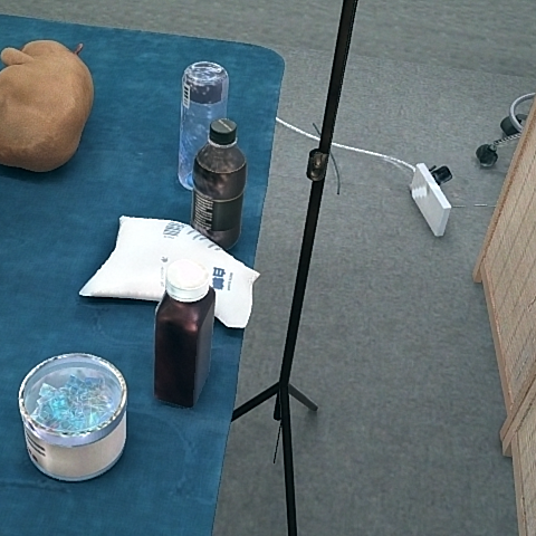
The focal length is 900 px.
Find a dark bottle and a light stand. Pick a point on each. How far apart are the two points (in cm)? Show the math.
Dark bottle: at (220, 166), depth ≈ 100.3 cm
Light stand: at (281, 385), depth ≈ 149.9 cm
Offset in the image plane ≈ 32.4 cm
Depth offset = 149.9 − 100.3 = 49.6 cm
Distance = √(offset in the image plane² + depth offset²) = √(32.4² + 49.6²) = 59.2 cm
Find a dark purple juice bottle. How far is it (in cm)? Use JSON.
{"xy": [192, 354], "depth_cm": 85.4}
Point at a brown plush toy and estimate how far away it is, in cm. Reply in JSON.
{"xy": [58, 104], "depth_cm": 110.5}
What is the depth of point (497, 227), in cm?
206.9
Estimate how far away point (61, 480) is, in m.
0.843
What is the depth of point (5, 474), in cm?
84.4
